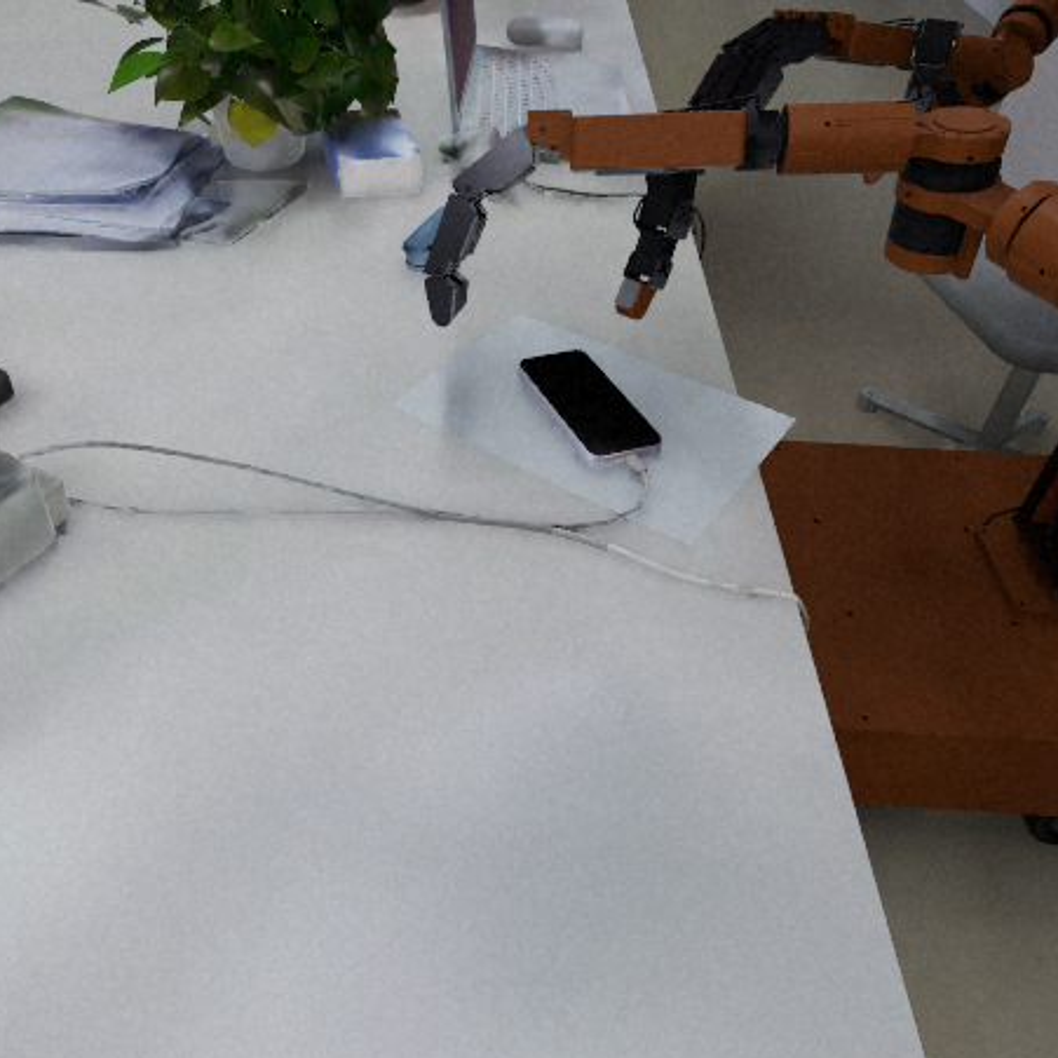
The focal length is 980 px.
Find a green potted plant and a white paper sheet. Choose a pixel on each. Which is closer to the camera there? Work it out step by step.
Green potted plant: at (249, 57), depth ≈ 111.9 cm
White paper sheet: at (697, 489), depth ≈ 80.7 cm
Comparison: 80.7 < 111.9
Closer: white paper sheet
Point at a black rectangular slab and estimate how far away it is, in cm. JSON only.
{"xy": [561, 397], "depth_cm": 86.6}
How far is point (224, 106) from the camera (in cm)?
118.7
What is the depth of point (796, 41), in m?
1.04
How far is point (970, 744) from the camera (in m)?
1.18
